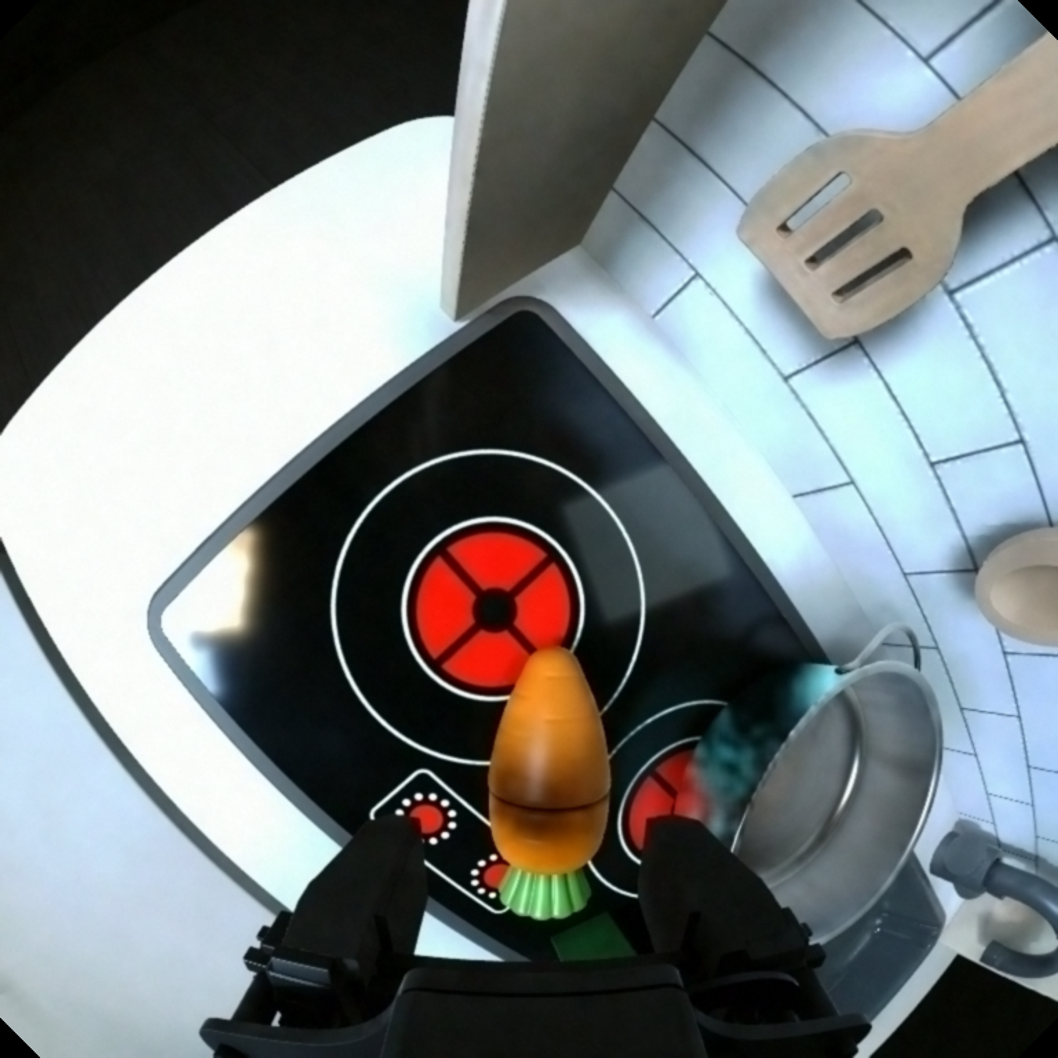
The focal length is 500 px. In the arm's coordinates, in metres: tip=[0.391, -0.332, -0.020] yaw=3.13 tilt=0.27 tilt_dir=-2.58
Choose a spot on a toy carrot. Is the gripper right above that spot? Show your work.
Toy carrot: at (533, 748)
Where the gripper would land: (511, 807)
Gap right in the picture: about 0.006 m
Gap up in the picture: about 0.019 m
Picture right, in the arm's axes = (cos(yaw), sin(yaw)) = (cos(3.13), sin(3.13)) = (-1.000, 0.012)
Picture up, in the arm's axes = (-sin(yaw), cos(yaw)) = (-0.012, -1.000)
Move = gap right * picture right + gap up * picture up = 0.006 * (-1.000, 0.012) + 0.019 * (-0.012, -1.000) = (-0.006, -0.019) m
New position = tip + move = (0.391, -0.332) + (-0.006, -0.019) = (0.385, -0.351) m
Distance to move = sqrt((-0.006)^2 + (-0.019)^2) = 0.01992 m
Lined up (within 0.02 m)? 0.01992 < 0.02, so yes
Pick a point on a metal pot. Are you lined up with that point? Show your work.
Metal pot: at (818, 799)
Where the gripper would land: (511, 807)
Gap right in the picture: about 0.154 m
Gap up in the picture: about -0.045 m
Picture right, in the arm's axes = (cos(yaw), sin(yaw)) = (cos(3.13), sin(3.13)) = (-1.000, 0.012)
Picture up, in the arm's axes = (-sin(yaw), cos(yaw)) = (-0.012, -1.000)
Move = gap right * picture right + gap up * picture up = 0.154 * (-1.000, 0.012) + (-0.045) * (-0.012, -1.000) = (-0.153, 0.047) m
New position = tip + move = (0.391, -0.332) + (-0.153, 0.047) = (0.238, -0.285) m
Distance to move = sqrt((-0.153)^2 + 0.047^2) = 0.160 m
Lined up (within 0.02 m)? 0.160 >= 0.02, so no
